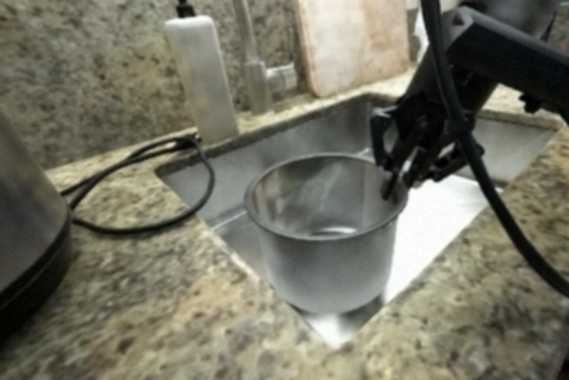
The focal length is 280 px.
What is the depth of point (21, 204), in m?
0.193
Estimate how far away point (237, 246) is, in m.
0.491
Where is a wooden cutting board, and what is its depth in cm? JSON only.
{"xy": [355, 13], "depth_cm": 66.9}
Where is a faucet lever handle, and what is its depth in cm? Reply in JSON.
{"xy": [290, 71], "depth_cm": 58.4}
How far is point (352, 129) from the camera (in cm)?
70.8
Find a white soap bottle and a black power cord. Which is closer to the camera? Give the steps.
White soap bottle: pixel (204, 99), depth ≈ 44.1 cm
Black power cord: pixel (95, 180), depth ≈ 33.2 cm
Comparison: 33.2 < 44.1
Answer: black power cord
